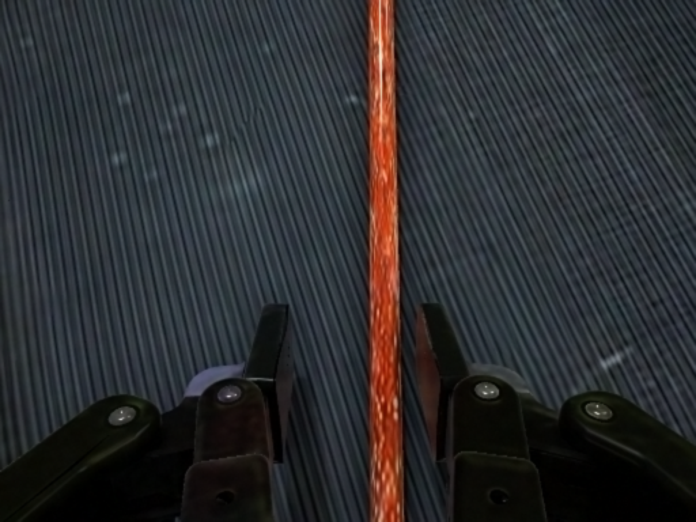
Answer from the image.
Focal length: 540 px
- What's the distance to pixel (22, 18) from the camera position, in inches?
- about 7.8 in
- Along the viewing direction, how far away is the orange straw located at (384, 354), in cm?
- about 14.8 cm
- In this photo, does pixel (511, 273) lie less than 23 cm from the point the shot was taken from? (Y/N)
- Y
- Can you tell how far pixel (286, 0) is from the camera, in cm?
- about 20.0 cm
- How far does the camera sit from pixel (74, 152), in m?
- about 0.180 m
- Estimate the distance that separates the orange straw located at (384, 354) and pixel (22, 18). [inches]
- about 7.1 in
